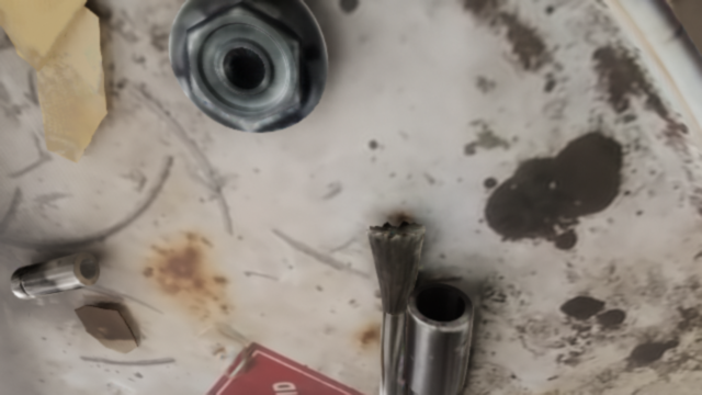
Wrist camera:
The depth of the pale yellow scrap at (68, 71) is 12 cm.
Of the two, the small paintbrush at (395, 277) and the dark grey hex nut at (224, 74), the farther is the small paintbrush.
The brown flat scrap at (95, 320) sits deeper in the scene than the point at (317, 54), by 6 cm.
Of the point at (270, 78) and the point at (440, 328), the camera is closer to the point at (270, 78).
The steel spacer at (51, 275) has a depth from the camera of 15 cm.
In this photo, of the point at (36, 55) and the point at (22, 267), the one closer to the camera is the point at (36, 55).
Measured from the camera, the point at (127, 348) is 18 cm away.
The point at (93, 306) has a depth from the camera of 17 cm.
